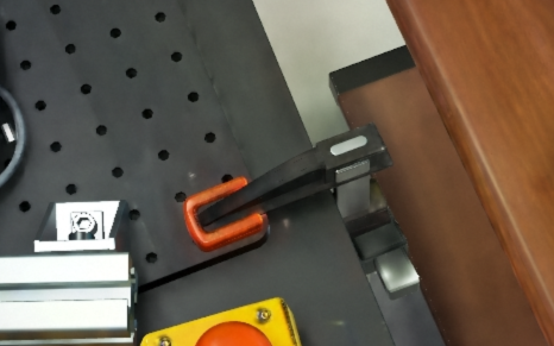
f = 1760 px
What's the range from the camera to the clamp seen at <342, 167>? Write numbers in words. eight hundred seventy-eight millimetres
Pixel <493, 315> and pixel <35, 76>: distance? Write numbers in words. seven hundred fifty-eight millimetres
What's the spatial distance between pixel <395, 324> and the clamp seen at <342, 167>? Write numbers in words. eight hundred four millimetres
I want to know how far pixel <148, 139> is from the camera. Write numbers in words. nine hundred fifteen millimetres
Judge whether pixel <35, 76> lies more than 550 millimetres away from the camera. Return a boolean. true
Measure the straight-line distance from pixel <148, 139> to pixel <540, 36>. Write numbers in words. two hundred fourteen millimetres
